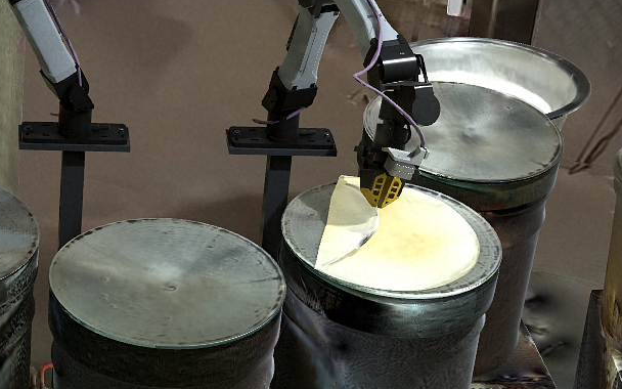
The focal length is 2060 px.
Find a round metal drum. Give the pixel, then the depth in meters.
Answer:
(201,303), 3.304 meters

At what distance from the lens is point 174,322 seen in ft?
10.647

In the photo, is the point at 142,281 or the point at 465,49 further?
the point at 465,49

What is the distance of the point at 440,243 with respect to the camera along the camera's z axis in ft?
11.703

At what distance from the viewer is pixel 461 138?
3.904 meters

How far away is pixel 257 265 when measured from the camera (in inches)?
134.33

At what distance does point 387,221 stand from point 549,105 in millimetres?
1042

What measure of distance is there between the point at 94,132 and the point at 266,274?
0.683 m

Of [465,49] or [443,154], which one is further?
[465,49]

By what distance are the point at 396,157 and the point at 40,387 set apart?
2.717 ft

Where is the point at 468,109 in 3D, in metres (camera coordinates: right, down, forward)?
(0.306, -0.166, 4.008)

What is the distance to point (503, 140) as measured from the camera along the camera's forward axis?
3.916 meters

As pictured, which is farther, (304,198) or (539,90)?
(539,90)

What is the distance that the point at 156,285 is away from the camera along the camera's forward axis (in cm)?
334.0

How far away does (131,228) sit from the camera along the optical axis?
347.3 centimetres

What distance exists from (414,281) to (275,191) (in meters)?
0.652

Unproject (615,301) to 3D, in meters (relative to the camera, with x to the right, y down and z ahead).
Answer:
(0.602, 0.212, 4.070)

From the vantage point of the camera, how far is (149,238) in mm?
3457

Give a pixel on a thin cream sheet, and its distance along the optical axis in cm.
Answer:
(434, 246), 355.6 cm
